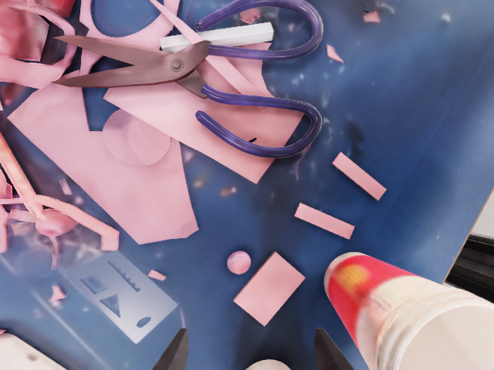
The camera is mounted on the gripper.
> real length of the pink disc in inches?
2.0 inches
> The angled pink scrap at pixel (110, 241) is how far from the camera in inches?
6.1 inches
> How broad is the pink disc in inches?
1.4 inches
